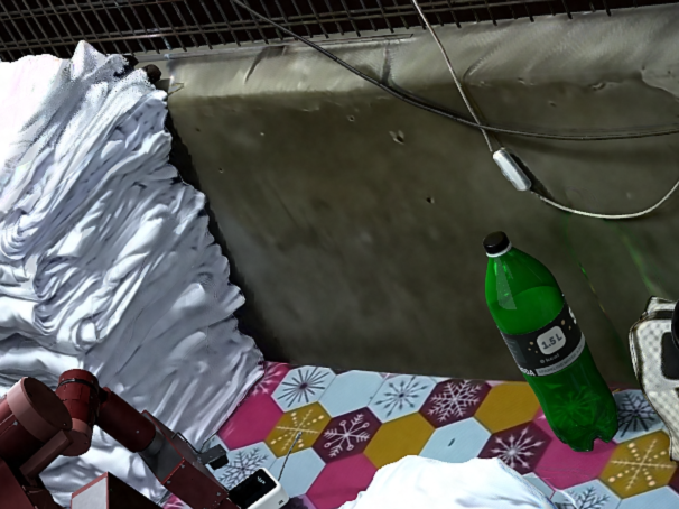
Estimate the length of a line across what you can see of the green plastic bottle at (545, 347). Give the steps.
Physical size ~ 8.8 cm
Edge pixels: (516, 363), (581, 330)
Size in the image = sqrt((581 - 516)**2 + (363 - 330)**2) = 73 px
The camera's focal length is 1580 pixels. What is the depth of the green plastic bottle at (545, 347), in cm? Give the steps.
Distance from the camera = focal length * physical size / size in the image = 1580 * 8.8 / 73 = 190.5 cm
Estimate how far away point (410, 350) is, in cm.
232.8
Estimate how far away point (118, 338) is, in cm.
223.6
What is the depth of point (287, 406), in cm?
238.7
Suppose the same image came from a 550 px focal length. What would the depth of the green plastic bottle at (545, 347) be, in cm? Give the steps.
Distance from the camera = focal length * physical size / size in the image = 550 * 8.8 / 73 = 66.3 cm
